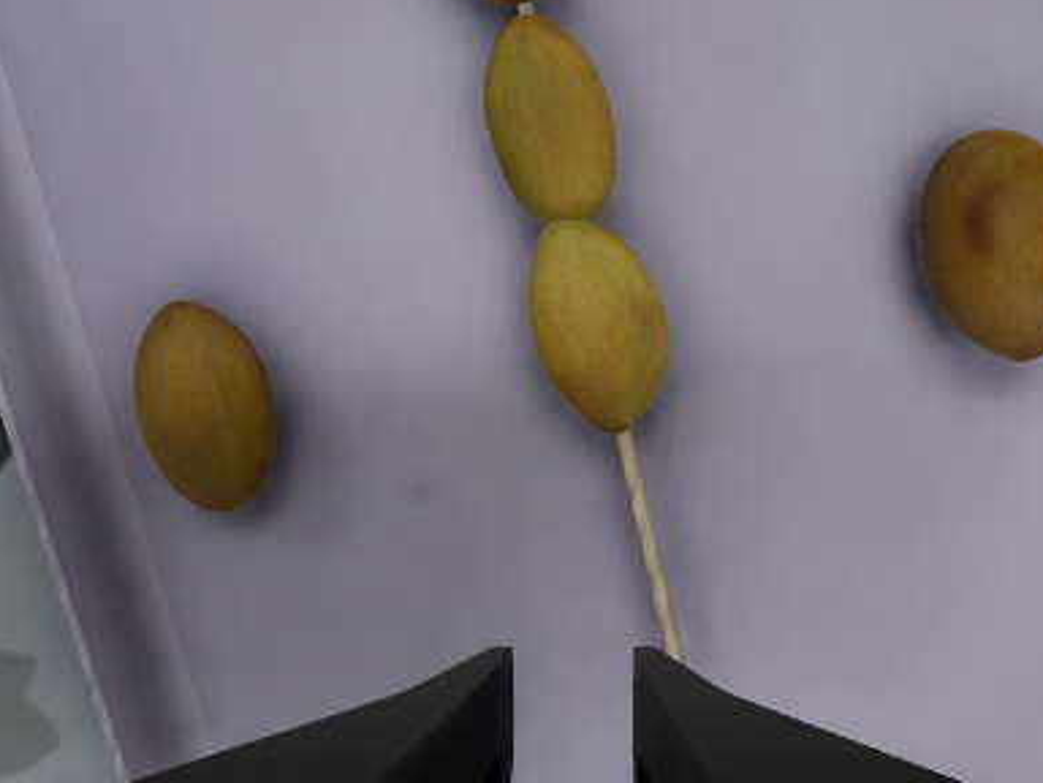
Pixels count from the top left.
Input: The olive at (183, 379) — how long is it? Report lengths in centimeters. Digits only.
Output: 3.6
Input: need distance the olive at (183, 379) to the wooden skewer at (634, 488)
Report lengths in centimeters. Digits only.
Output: 8.0
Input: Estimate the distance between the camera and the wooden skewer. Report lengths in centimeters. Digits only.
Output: 18.9
